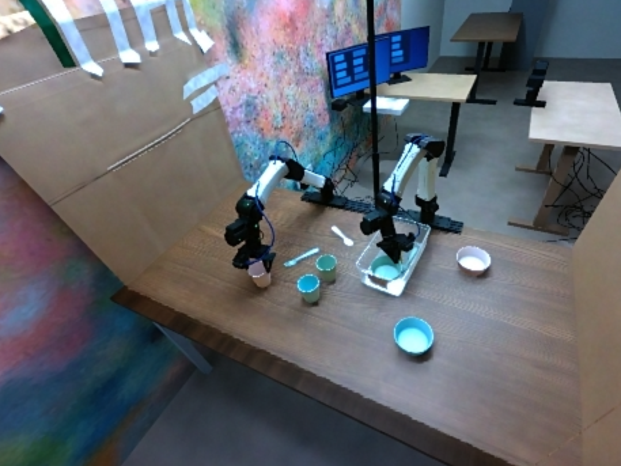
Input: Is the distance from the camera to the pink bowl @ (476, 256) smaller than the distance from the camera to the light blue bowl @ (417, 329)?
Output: No.
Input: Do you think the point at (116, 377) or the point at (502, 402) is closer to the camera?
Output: point at (502, 402)
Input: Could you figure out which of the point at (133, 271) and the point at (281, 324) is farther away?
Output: point at (133, 271)
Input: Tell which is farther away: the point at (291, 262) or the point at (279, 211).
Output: point at (279, 211)
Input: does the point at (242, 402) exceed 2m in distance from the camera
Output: No.
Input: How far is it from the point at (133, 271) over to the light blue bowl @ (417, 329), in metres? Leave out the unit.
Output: 1.18
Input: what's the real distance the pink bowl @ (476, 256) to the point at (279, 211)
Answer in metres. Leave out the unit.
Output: 0.93
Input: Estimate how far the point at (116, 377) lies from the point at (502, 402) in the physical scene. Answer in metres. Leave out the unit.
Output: 1.53
